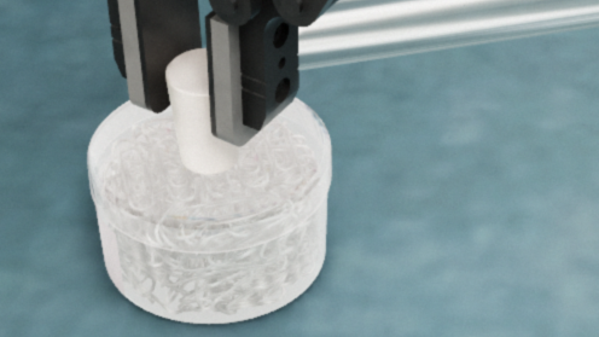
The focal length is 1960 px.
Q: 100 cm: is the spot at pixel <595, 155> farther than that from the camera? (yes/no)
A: no
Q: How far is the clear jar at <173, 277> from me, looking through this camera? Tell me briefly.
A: Estimated at 48.8 cm.
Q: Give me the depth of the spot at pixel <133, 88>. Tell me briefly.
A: Roughly 47.9 cm.
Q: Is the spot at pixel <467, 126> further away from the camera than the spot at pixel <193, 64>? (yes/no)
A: yes
